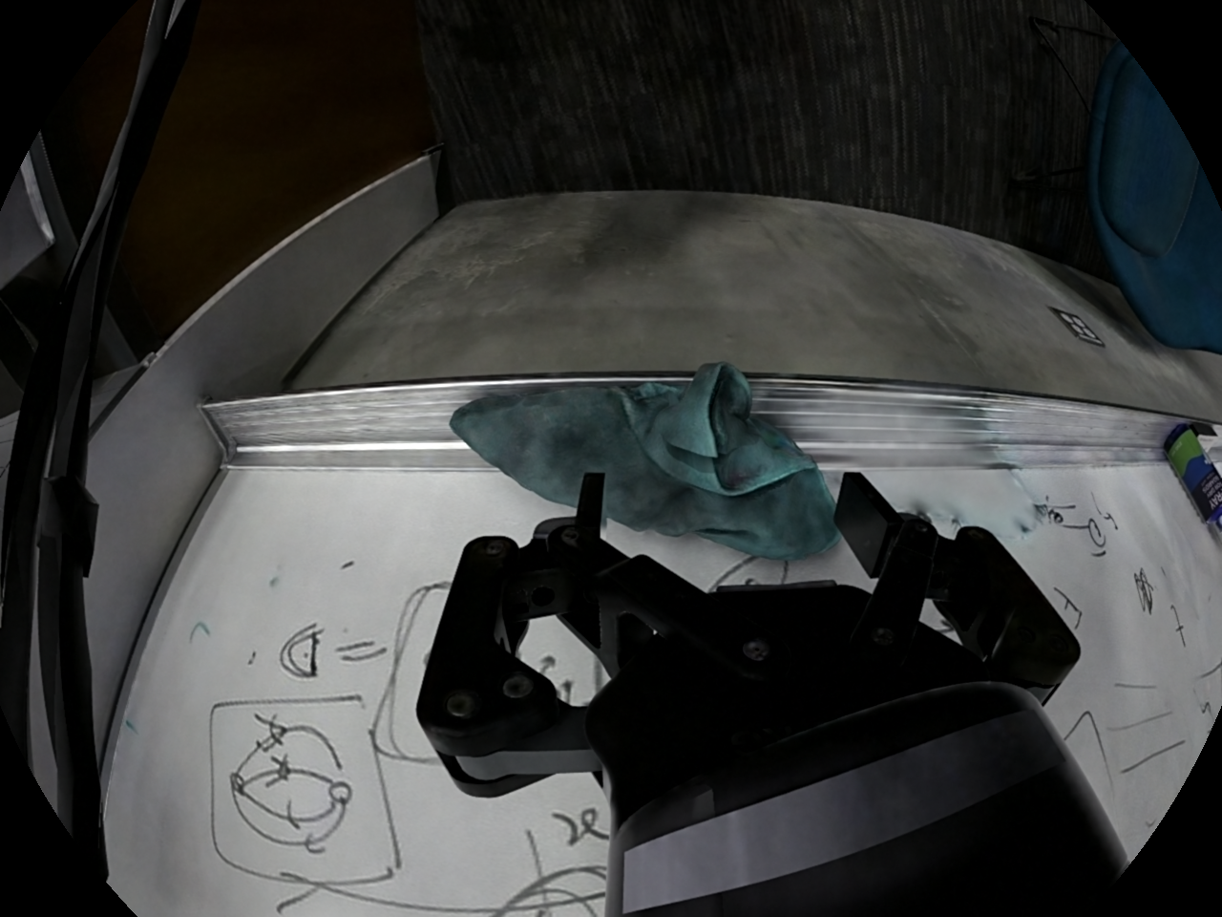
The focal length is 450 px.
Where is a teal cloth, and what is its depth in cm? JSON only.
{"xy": [735, 489], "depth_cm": 23.9}
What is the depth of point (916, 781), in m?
0.027
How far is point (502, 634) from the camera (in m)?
0.091
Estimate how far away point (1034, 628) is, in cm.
6.6
